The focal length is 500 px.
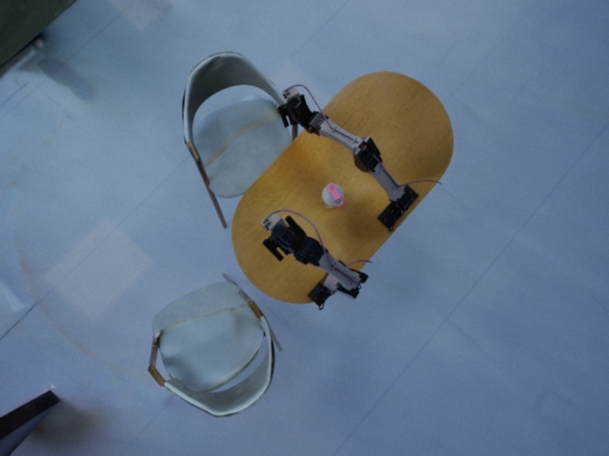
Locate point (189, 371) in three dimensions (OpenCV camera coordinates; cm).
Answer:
(-50.4, 63.3, 219.7)

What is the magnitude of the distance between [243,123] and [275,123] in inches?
5.91

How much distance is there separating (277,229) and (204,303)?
31.19 inches

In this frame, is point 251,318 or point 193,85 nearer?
point 193,85

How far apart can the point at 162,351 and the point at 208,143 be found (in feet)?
3.16

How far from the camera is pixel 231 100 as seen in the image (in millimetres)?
2377

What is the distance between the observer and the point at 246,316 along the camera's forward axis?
2264mm

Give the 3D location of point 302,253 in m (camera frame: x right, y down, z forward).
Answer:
(-0.006, 0.082, 1.581)

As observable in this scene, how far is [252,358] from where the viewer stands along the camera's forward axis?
2246 mm

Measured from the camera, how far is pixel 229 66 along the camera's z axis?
6.888 feet

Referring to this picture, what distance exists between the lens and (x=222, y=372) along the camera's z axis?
2216mm

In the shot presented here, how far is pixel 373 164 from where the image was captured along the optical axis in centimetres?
199.1

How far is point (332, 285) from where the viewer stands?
6.240 feet

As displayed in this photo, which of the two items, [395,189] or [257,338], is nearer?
[395,189]

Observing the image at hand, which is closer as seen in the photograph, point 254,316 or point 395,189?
point 395,189

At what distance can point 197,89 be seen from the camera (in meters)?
2.12

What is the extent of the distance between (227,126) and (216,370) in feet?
3.68

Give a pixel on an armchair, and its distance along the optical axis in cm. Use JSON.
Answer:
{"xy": [239, 147], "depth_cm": 234.3}
